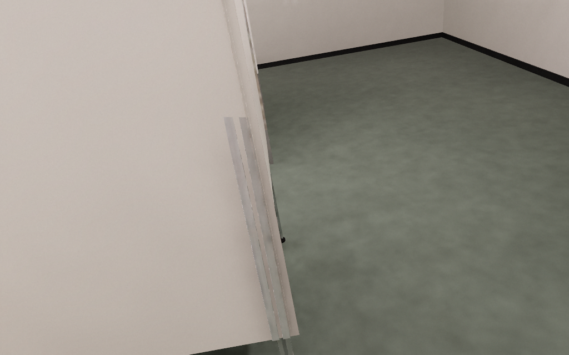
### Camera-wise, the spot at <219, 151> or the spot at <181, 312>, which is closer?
The spot at <219, 151>

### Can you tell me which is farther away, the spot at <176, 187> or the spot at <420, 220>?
The spot at <420, 220>

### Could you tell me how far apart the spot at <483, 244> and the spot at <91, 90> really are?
202.2 cm

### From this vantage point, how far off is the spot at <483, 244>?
204.4 cm

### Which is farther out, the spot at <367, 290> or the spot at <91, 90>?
The spot at <367, 290>

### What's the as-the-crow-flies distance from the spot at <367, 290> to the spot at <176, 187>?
143.9 cm

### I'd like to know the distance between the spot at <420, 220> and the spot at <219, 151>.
188.0 cm

